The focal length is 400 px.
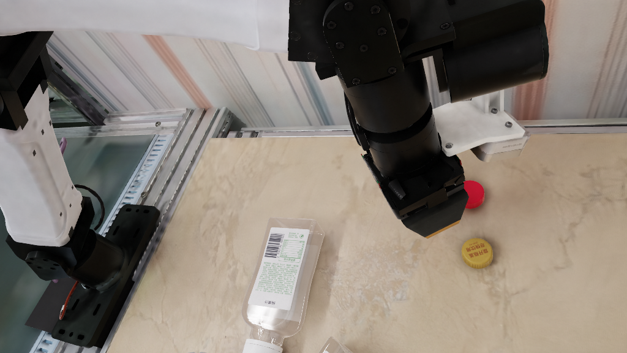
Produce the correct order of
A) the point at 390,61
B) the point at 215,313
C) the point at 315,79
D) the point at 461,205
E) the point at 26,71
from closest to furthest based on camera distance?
the point at 390,61 → the point at 26,71 → the point at 461,205 → the point at 215,313 → the point at 315,79

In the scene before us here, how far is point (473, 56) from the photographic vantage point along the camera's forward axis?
242 millimetres

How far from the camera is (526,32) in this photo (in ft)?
0.763

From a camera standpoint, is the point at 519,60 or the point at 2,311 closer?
the point at 519,60

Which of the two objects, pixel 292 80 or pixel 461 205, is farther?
pixel 292 80

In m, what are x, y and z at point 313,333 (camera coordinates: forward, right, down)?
(0.431, 0.000, 0.169)

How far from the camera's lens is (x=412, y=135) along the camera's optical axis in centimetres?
29.2

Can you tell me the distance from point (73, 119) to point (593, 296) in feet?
3.272

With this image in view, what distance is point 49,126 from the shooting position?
34.2cm

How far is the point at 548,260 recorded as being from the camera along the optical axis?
395mm

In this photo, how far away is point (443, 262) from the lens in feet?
1.404

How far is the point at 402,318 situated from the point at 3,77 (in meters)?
0.385

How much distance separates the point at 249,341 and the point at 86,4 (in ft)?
1.086

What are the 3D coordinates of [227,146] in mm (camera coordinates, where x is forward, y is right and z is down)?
(651, -140, -49)

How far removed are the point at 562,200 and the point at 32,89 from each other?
50.1 cm

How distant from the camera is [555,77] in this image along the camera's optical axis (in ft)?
1.608

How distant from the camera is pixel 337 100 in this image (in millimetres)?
628
